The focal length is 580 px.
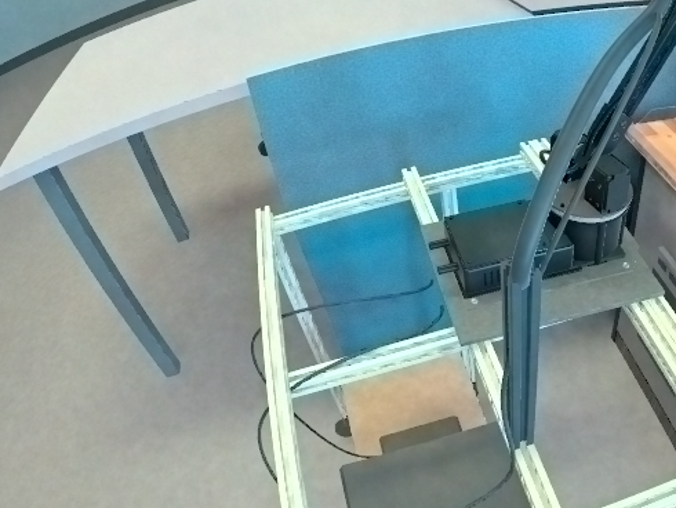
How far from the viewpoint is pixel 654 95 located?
3.019 feet

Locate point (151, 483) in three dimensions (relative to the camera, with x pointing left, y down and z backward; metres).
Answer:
(0.450, 0.505, -1.214)

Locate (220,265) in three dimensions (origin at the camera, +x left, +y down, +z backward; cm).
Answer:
(35.5, 3.0, -171.3)

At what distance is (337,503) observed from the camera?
1.076 m

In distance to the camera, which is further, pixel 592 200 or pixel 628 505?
pixel 592 200

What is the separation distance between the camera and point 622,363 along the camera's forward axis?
1138 millimetres

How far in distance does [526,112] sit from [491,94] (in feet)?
0.243

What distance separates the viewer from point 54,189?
3.435 ft

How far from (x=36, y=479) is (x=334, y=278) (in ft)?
3.151

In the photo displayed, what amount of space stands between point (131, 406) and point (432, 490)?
102.0cm

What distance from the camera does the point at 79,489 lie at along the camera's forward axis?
124.8 centimetres

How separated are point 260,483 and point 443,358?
47.8 cm

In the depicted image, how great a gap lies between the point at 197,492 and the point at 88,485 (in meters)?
0.319

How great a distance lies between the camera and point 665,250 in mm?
856

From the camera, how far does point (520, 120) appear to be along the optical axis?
36.87 inches

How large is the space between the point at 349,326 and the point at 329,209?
1.704 feet

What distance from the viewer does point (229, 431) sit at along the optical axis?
1269mm

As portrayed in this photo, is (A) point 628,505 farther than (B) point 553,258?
No

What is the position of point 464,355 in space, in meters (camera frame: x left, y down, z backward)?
(-0.237, 0.191, -1.057)

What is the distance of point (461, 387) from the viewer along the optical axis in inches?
39.68
